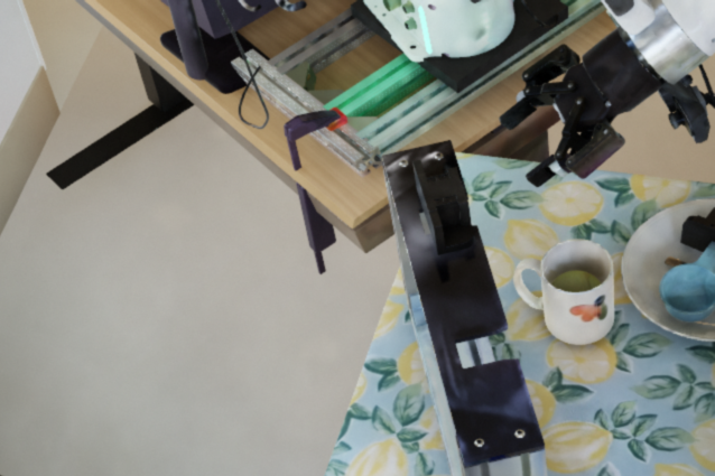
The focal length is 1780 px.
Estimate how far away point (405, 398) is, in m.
2.084
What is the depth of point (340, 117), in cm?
235.9
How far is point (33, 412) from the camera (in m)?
3.122
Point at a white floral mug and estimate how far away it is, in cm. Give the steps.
Pixel: (577, 328)
Endpoints: (551, 247), (595, 341)
Span in pixels = sqrt((595 - 551)^2 + (341 - 247)^2) = 104 px
Actual span ≈ 12.3 cm
Distance = focal length * actual span / span in pixels = 1780 * 12.3 / 104 = 210.5 cm
